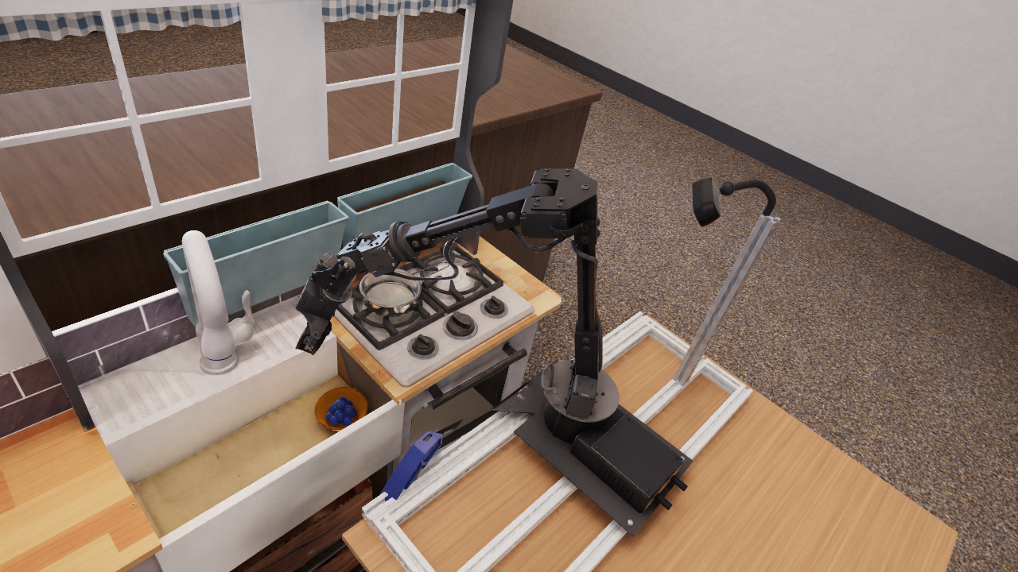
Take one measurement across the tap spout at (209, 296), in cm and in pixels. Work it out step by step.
Actual size ≈ 15.3 cm
Edges: (197, 230), (221, 360)
Apparent size = √((221 - 197)² + (360 - 230)²) = 132 px
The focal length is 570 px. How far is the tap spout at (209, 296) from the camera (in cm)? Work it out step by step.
Distance = focal length × actual size / apparent size = 570 × 15.3 / 132 = 66.1 cm
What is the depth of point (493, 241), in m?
1.57
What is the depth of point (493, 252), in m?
1.15
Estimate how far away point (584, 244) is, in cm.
61.9
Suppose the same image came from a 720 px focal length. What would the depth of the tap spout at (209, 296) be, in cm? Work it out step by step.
Distance = focal length × actual size / apparent size = 720 × 15.3 / 132 = 83.5 cm
